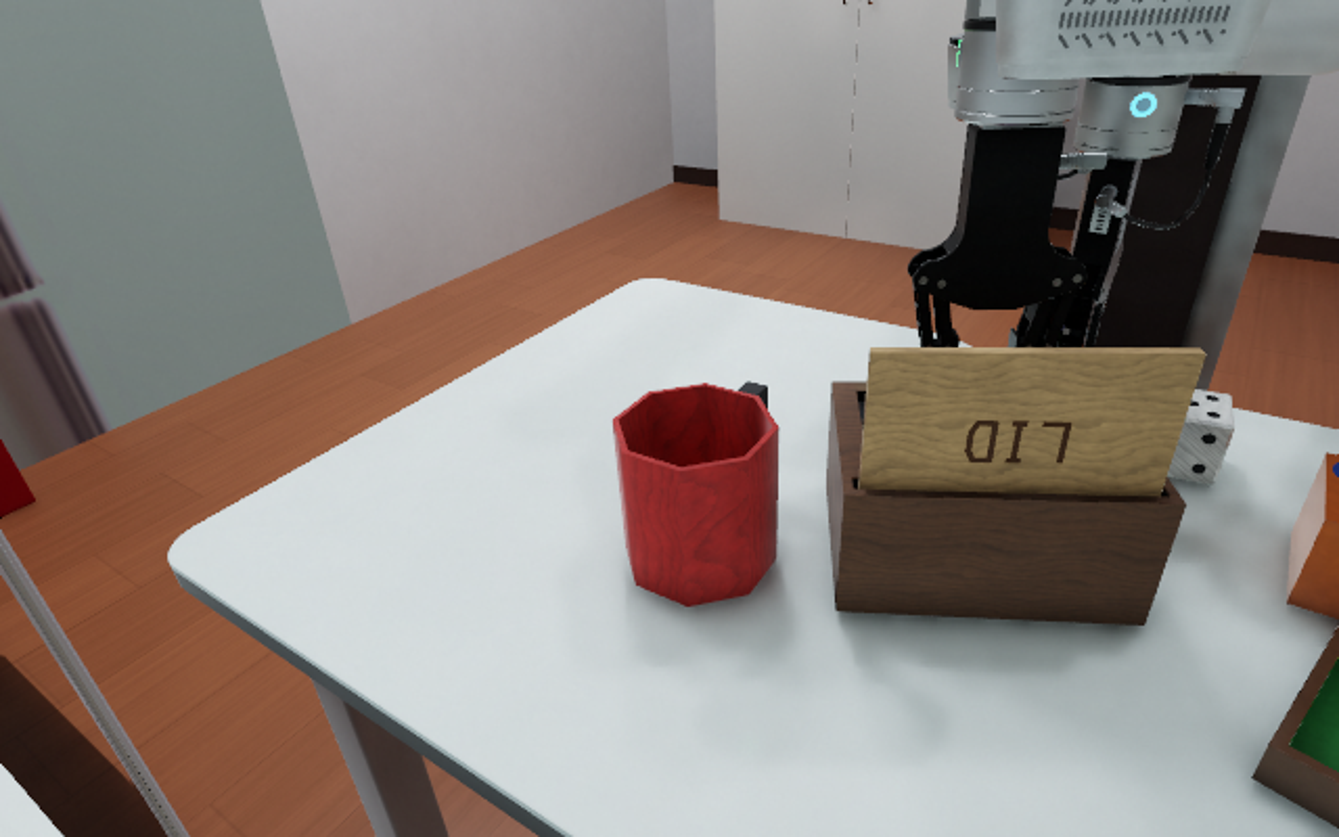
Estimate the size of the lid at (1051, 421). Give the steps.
Physical size ≈ 15.0 cm
Edge pixels: (864, 421), (1183, 421)
Size in pixels = 1183 - 864 = 319 px
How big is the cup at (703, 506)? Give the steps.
Physical size ≈ 13.4 cm
Edge pixels: (691, 385), (714, 602)
Size in pixels = √((714 - 691)² + (602 - 385)²) = 218 px
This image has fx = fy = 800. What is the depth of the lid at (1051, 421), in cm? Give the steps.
Depth = focal length × physical size / size in pixels = 800 × 15.0 / 319 = 37.6 cm
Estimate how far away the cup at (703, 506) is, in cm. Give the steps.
Depth = focal length × physical size / size in pixels = 800 × 13.4 / 218 = 49.2 cm
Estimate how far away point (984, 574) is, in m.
0.437
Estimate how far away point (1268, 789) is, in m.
0.358
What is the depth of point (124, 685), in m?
1.419
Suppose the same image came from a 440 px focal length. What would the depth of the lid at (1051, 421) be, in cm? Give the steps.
Depth = focal length × physical size / size in pixels = 440 × 15.0 / 319 = 20.7 cm
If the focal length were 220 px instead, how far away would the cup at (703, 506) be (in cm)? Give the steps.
Depth = focal length × physical size / size in pixels = 220 × 13.4 / 218 = 13.5 cm
